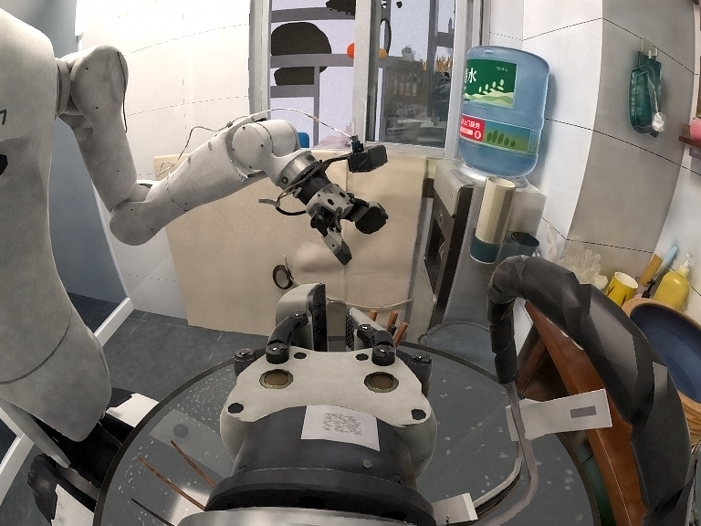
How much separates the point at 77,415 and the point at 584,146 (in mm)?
1200

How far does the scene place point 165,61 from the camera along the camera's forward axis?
0.97 meters

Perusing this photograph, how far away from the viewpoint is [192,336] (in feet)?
5.14

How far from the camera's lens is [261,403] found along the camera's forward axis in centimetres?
9.4

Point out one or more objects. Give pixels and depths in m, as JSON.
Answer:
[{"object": "hanging pouch", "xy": [649, 105], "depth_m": 0.453}, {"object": "yellow soap bottle", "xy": [670, 292], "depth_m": 0.534}, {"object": "water jug", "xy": [499, 101], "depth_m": 0.713}]

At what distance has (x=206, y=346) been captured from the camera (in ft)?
4.96

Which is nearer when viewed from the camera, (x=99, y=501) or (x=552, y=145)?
(x=99, y=501)

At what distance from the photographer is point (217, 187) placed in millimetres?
479

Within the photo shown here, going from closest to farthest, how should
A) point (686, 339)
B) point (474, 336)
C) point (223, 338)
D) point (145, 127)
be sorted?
point (686, 339) < point (474, 336) < point (145, 127) < point (223, 338)

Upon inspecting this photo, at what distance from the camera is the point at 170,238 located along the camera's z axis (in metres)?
1.38

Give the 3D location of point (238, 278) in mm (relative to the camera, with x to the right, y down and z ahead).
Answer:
(-550, 79, 1458)

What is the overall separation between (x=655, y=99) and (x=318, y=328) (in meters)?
0.94

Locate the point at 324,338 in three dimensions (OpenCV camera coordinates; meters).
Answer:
(-0.016, 0.047, 0.188)

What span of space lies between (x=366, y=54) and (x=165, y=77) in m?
0.86

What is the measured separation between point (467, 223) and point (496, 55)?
1.656ft

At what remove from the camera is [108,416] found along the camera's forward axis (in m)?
0.70

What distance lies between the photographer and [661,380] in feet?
0.06

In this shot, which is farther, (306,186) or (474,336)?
(474,336)
